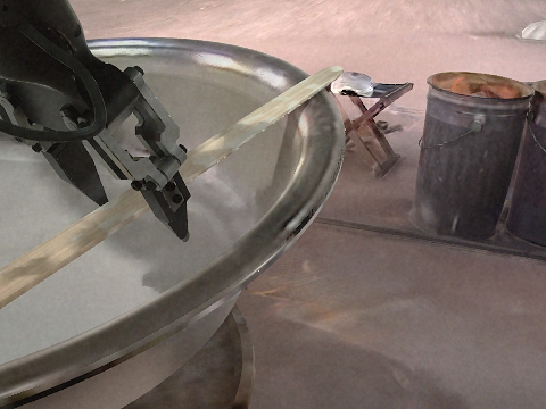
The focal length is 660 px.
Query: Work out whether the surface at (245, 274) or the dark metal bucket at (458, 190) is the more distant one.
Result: The dark metal bucket at (458, 190).
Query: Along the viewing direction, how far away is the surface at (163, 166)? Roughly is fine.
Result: 33 centimetres.
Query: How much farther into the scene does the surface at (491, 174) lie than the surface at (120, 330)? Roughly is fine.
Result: 163 centimetres.
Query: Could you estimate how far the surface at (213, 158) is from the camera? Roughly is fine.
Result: 43 centimetres.
